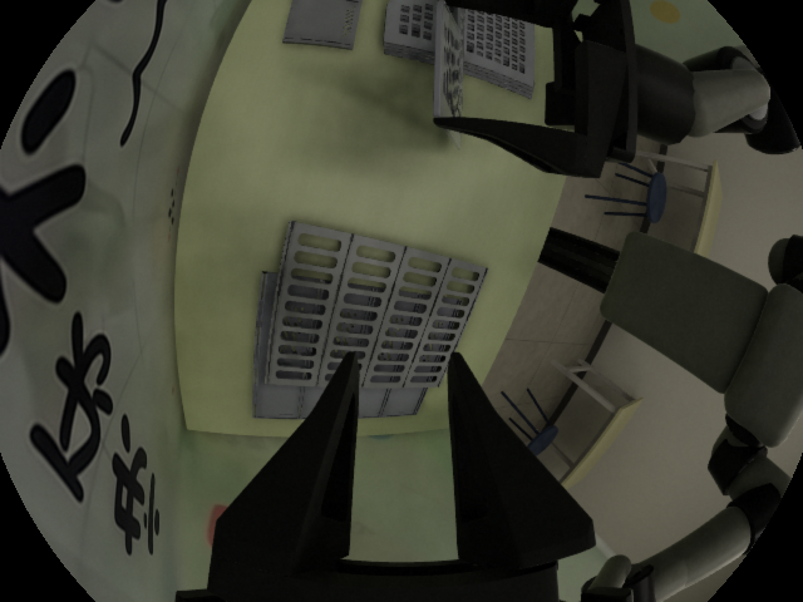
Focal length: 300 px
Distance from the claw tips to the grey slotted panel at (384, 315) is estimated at 33.0 cm.
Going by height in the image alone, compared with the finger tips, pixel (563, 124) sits higher.
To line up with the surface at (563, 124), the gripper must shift right.
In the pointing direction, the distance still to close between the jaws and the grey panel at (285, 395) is 14.5 cm.
